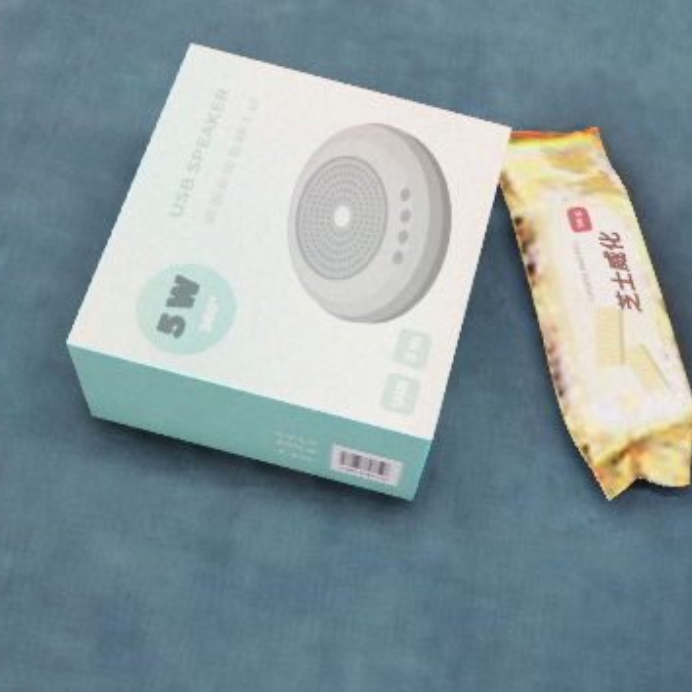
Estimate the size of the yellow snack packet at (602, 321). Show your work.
Physical size: about 20.1 cm
Edges: (545, 133), (650, 480)
Apparent size = sqrt((650 - 545)^2 + (480 - 133)^2) = 363 px
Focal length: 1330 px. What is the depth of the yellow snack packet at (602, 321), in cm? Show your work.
Distance = focal length * physical size / apparent size = 1330 * 20.1 / 363 = 73.6 cm
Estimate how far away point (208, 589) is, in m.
0.620
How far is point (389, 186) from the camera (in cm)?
62.7
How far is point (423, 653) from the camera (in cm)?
62.0
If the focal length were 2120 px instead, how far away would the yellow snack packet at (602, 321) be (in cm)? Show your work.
Distance = focal length * physical size / apparent size = 2120 * 20.1 / 363 = 117.4 cm
